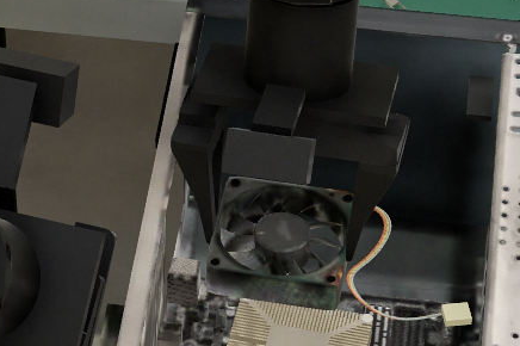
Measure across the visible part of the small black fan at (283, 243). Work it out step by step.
Physical span ≈ 7.2 cm
Edge pixels: (213, 233), (345, 252)
Span in pixels = √((345 − 213)² + (252 − 233)²) = 133 px
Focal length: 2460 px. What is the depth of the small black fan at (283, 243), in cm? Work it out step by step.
Distance from the camera = focal length × physical span ÷ span in pixels = 2460 × 7.2 ÷ 133 = 133.2 cm
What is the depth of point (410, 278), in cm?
150.4
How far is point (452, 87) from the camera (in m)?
1.453
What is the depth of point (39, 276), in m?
1.091
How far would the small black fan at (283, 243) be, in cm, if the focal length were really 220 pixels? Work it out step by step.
Distance from the camera = focal length × physical span ÷ span in pixels = 220 × 7.2 ÷ 133 = 11.9 cm
